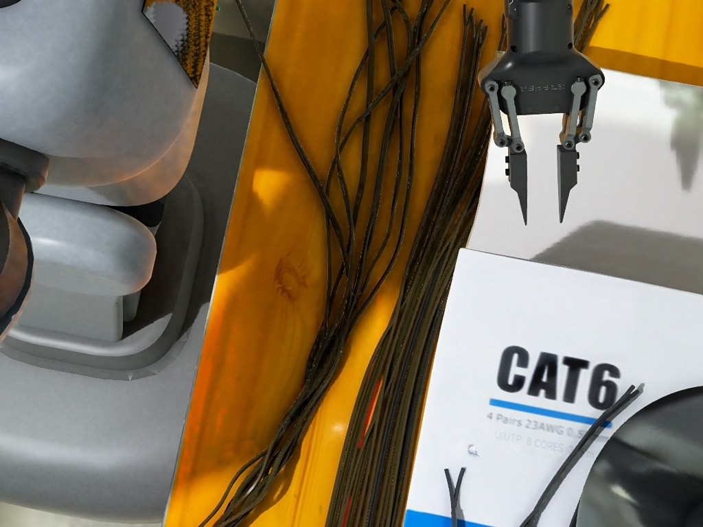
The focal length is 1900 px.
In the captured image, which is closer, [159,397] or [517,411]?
[517,411]

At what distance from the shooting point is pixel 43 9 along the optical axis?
45.76 inches

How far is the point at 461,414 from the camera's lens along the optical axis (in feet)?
4.831

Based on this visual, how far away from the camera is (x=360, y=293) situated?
173.6 cm

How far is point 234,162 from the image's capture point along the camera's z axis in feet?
7.276

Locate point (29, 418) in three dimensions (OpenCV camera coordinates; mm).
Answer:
(-364, 175, 2153)

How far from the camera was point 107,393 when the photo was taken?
215.5cm

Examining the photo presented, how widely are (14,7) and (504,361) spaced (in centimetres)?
51.2

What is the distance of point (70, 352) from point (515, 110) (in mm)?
837

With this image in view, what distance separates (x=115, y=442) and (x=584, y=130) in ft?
2.940

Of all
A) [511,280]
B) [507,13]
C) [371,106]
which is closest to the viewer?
[507,13]

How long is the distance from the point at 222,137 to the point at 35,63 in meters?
1.067

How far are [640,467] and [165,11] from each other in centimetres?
49.5

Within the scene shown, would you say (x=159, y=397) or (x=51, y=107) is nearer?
(x=51, y=107)

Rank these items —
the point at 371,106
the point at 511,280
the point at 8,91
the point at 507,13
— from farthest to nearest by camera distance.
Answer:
the point at 371,106 > the point at 511,280 > the point at 507,13 > the point at 8,91

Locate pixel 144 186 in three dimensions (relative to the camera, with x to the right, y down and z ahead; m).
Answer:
(-0.158, -0.059, 1.458)

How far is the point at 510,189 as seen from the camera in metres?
1.714

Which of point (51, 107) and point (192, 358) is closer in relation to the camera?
point (51, 107)

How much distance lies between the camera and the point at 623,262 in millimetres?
1711

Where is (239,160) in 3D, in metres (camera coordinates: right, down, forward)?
(-0.131, -0.120, 2.219)

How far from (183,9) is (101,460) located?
38.02 inches

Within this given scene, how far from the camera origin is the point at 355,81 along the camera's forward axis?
70.23 inches

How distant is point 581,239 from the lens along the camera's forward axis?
1712 mm
